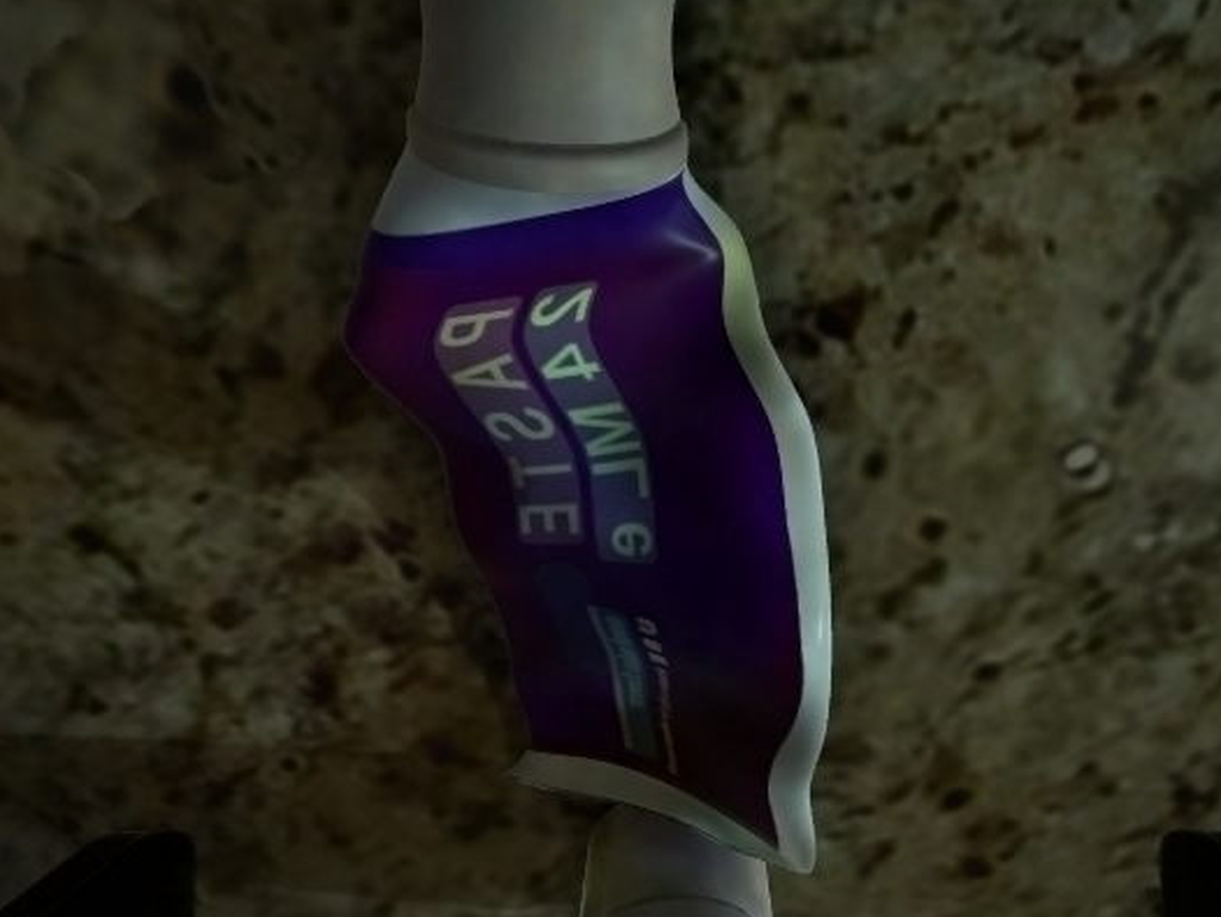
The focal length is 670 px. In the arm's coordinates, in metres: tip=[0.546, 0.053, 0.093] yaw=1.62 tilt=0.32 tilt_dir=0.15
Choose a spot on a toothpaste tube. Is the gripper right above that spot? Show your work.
Toothpaste tube: pixel (651, 446)
Spot straight below the gripper: (681, 641)
Error right in the picture ≈ -0.004 m
Error up in the picture ≈ 0.025 m
Picture right, in the arm's axes = (cos(yaw), sin(yaw)) = (cos(1.62), sin(1.62)) = (-0.049, 0.999)
Picture up, in the arm's axes = (-sin(yaw), cos(yaw)) = (-0.999, -0.049)
Move = error right × picture right + error up × picture up = -0.004 × (-0.049, 0.999) + 0.025 × (-0.999, -0.049) = (-0.025, -0.005) m
New position = tip + move = (0.546, 0.053) + (-0.025, -0.005) = (0.521, 0.048) m
Length of the move = √((-0.025)² + (-0.005)²) = 0.025 m
Lined up (within 0.02 m)? 0.025 ≥ 0.02, so no
